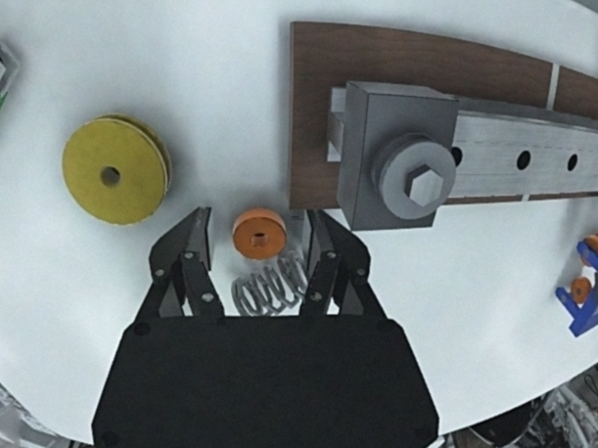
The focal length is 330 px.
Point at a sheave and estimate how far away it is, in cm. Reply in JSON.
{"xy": [99, 138], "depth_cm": 13.9}
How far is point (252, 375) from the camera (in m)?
0.07
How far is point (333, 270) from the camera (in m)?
0.12
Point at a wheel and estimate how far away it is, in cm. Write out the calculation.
Location: (259, 248)
Edges: (233, 234), (285, 234)
Size in the image = 285 − 233 = 52 px
Actual size ≈ 2.7 cm
Distance from the camera = focal length × actual size / size in the image = 330 × 2.7 / 52 = 17.1 cm
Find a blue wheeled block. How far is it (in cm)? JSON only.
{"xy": [583, 287], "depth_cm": 19.4}
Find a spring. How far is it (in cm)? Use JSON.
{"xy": [297, 278], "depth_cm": 15.9}
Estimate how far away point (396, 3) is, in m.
0.12
